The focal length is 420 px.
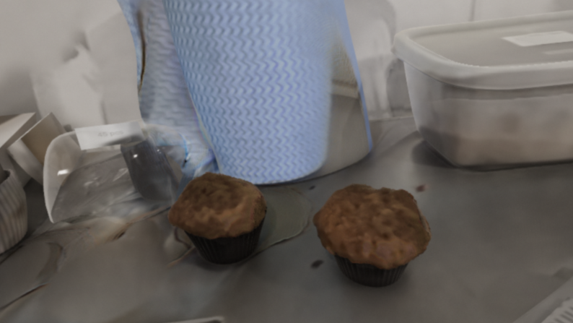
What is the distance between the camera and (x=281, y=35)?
14.66 inches

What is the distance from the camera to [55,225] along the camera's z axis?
392mm

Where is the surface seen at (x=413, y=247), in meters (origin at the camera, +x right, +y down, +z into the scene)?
(0.079, 0.053, 0.267)

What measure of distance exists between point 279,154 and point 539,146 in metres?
0.246

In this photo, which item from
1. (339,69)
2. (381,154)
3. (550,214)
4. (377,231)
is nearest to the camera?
(377,231)

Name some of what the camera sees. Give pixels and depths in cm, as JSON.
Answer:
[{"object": "blue wiping cloth roll", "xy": [261, 118], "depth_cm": 40.2}, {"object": "brown muffin", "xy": [221, 226], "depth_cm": 29.8}]

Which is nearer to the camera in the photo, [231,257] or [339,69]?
[231,257]

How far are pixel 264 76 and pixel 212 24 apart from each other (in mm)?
66

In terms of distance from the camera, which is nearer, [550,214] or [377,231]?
[377,231]

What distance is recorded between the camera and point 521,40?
0.436 meters

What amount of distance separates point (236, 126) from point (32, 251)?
217 millimetres

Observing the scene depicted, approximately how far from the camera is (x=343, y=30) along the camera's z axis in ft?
1.380

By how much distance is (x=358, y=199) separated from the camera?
0.296 meters

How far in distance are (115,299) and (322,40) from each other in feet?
0.939

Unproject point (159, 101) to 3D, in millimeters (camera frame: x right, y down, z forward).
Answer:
(-133, -63, 427)

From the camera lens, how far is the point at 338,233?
0.902 feet

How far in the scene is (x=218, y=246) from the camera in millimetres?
308

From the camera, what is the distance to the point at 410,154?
479 millimetres
